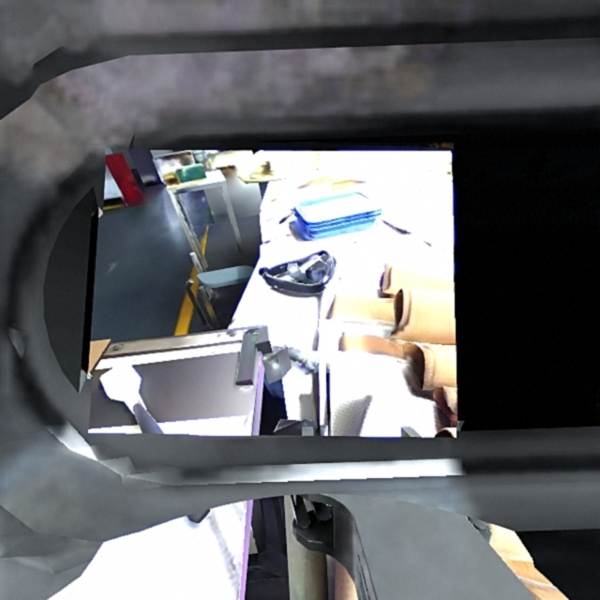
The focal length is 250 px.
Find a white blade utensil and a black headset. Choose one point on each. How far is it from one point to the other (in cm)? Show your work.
White blade utensil: pixel (128, 382), depth ≈ 32.8 cm
Black headset: pixel (320, 269), depth ≈ 56.7 cm
Gap across the image ≈ 32.4 cm
Depth gap = 56.7 - 32.8 = 23.9 cm
Total distance = √(gap across the image² + depth gap²) = √(32.4² + 23.9²) = 40.3 cm
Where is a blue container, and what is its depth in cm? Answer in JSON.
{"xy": [364, 220], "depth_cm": 86.2}
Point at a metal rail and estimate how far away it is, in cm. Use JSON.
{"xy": [112, 352], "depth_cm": 38.4}
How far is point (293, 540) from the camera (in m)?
0.272
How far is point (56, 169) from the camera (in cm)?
1.7
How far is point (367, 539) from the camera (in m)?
0.084
